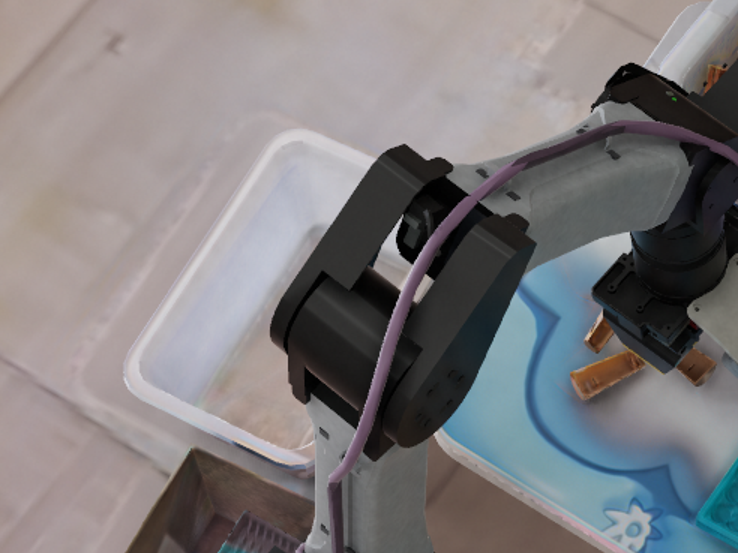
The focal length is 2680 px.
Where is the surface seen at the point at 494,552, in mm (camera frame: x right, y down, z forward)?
(107, 237, 2300)

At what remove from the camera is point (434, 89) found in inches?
99.56

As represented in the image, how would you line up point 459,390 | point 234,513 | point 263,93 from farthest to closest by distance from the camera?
point 263,93 > point 234,513 > point 459,390

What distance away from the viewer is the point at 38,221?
2.504 meters

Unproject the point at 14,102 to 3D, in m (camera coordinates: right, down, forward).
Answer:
(-0.339, -0.166, 2.570)

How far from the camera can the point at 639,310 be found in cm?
165.5

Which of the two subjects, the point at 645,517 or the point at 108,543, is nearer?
the point at 645,517

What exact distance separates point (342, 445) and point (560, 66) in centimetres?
116.3

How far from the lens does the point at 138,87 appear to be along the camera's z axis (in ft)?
8.410

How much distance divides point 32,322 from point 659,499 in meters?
0.879

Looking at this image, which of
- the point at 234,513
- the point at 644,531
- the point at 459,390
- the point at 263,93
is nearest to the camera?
the point at 459,390

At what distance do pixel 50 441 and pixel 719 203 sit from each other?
1008 millimetres

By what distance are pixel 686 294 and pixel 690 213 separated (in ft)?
0.424

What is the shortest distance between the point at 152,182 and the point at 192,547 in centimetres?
37.9

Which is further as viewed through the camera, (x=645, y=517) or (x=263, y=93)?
(x=263, y=93)

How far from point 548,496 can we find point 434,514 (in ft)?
1.923

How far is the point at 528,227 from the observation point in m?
1.356

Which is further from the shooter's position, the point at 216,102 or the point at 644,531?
the point at 216,102

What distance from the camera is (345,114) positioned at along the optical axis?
2525mm

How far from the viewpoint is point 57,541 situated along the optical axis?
2.346m

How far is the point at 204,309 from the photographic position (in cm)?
235.6

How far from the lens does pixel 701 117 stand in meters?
1.509

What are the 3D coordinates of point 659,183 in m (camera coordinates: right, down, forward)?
(0.159, -0.051, 1.464)
